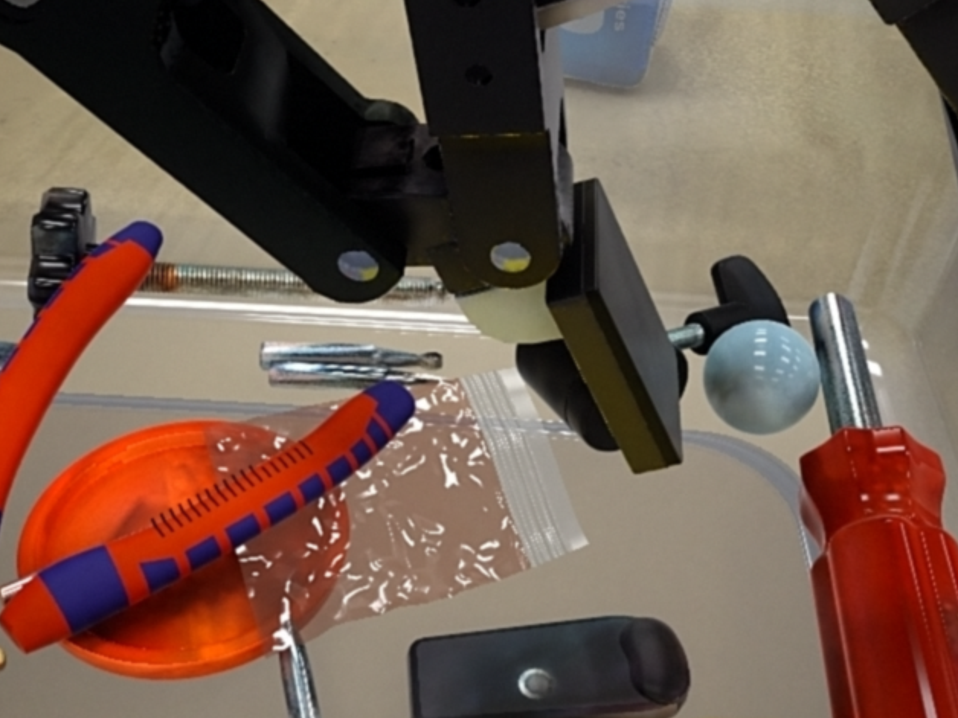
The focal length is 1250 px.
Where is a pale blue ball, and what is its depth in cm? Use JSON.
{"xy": [748, 384], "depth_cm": 26.0}
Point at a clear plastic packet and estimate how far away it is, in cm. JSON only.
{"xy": [479, 497], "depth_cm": 25.0}
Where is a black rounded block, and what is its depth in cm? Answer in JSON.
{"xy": [478, 683], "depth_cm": 21.7}
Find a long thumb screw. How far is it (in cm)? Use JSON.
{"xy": [69, 240], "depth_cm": 26.8}
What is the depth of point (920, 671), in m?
0.196
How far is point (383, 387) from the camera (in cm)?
25.1
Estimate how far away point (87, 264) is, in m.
0.267
